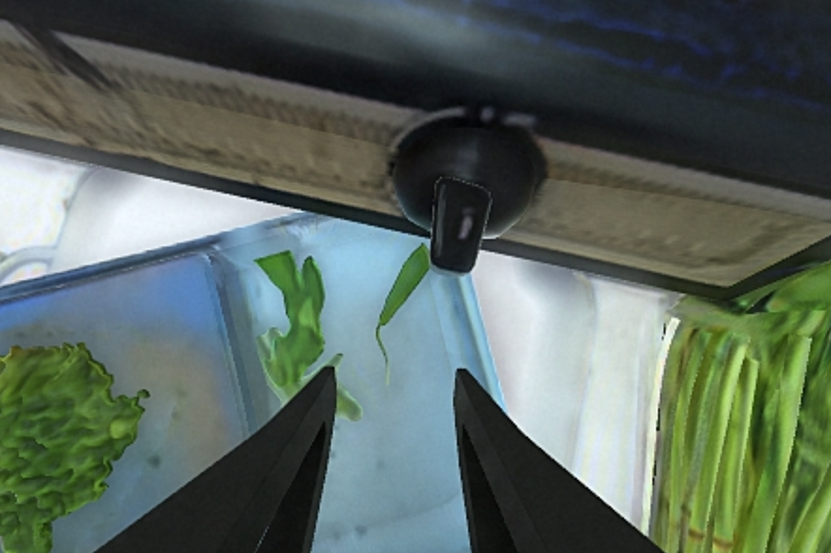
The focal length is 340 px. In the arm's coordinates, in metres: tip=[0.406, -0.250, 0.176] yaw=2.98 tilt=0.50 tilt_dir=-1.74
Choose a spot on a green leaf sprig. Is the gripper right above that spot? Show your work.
Green leaf sprig: pixel (301, 318)
Going straight down, the gripper lands at: (398, 335)
Error right in the picture ≈ -0.053 m
Error up in the picture ≈ 0.009 m
Picture right, in the arm's axes = (cos(yaw), sin(yaw)) = (cos(2.98), sin(2.98)) = (-0.987, 0.161)
Picture up, in the arm's axes = (-sin(yaw), cos(yaw)) = (-0.161, -0.987)
Move = error right * picture right + error up * picture up = -0.053 * (-0.987, 0.161) + 0.009 * (-0.161, -0.987) = (0.051, -0.017) m
Goal = tip + move = (0.406, -0.250) + (0.051, -0.017) = (0.457, -0.267) m
Length of the move = sqrt(0.051^2 + (-0.017)^2) = 0.054 m
Lined up (within 0.02 m)? 0.054 >= 0.02, so no
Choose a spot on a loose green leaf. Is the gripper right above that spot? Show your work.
Loose green leaf: pixel (403, 281)
Going straight down, the gripper lands at: (398, 335)
Error right in the picture ≈ 0.002 m
Error up in the picture ≈ 0.030 m
Picture right, in the arm's axes = (cos(yaw), sin(yaw)) = (cos(2.98), sin(2.98)) = (-0.987, 0.161)
Picture up, in the arm's axes = (-sin(yaw), cos(yaw)) = (-0.161, -0.987)
Move = error right * picture right + error up * picture up = 0.002 * (-0.987, 0.161) + 0.030 * (-0.161, -0.987) = (-0.007, -0.029) m
Goal = tip + move = (0.406, -0.250) + (-0.007, -0.029) = (0.399, -0.279) m
Length of the move = sqrt((-0.007)^2 + (-0.029)^2) = 0.030 m
Lined up (within 0.02 m)? 0.030 >= 0.02, so no
